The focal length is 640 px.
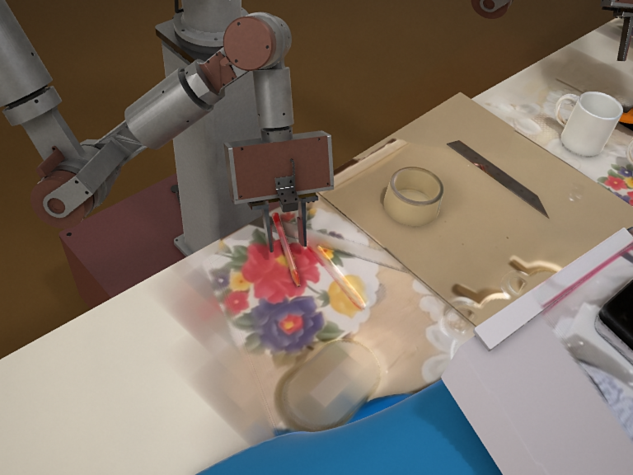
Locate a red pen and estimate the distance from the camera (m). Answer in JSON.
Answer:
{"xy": [278, 223], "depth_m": 1.027}

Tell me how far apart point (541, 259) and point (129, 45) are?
2137mm

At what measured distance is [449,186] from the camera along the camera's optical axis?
1.128 metres

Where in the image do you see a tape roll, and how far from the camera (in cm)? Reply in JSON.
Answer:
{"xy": [422, 204], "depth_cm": 102.3}

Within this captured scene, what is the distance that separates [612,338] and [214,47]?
767 millimetres

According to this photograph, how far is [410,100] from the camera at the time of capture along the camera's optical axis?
2554 mm

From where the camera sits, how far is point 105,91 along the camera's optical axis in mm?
2434

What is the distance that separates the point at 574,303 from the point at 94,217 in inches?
49.62

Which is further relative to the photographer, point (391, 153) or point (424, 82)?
point (424, 82)

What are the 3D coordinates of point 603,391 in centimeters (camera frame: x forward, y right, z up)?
(61.2, 27.6, -14.8)

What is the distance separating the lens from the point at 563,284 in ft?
2.253

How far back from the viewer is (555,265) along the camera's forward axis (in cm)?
102.7

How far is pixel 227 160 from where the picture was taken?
3.026 feet

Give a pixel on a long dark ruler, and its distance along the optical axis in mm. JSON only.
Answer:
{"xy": [513, 185], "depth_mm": 1139}

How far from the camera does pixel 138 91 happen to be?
96.47 inches

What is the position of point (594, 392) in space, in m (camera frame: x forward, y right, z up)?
(0.611, 0.267, -0.148)

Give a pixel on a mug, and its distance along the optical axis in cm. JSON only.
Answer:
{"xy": [593, 138], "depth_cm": 118.2}

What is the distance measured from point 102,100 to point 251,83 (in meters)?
1.422

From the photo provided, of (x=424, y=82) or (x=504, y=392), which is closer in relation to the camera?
(x=504, y=392)

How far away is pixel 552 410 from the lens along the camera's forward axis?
0.598 m

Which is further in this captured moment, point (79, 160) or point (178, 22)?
point (178, 22)
